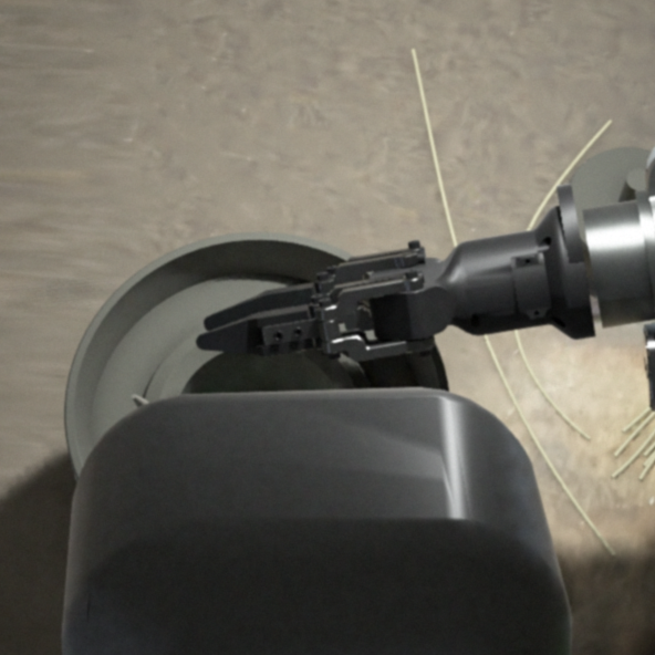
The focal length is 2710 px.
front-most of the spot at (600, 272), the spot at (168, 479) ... the spot at (168, 479)
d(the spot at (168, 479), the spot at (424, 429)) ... 0.08 m
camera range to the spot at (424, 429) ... 0.83 m
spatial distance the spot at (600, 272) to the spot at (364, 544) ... 0.61 m
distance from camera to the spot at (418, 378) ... 1.47 m
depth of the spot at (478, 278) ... 1.36 m
